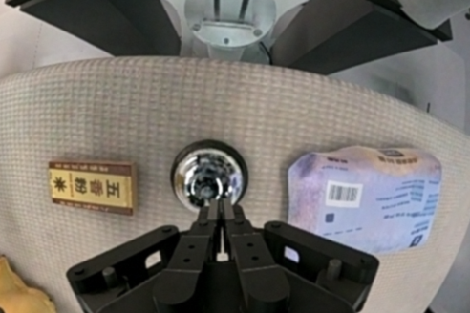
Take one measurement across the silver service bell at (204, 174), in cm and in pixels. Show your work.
Physical size ≈ 8.0 cm
Endpoints: (171, 183), (246, 165)
Size in pixels = sqrt((246 - 171)^2 + (183 - 165)^2) = 77 px
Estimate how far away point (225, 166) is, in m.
0.21
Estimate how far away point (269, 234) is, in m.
0.10
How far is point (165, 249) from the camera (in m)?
0.10
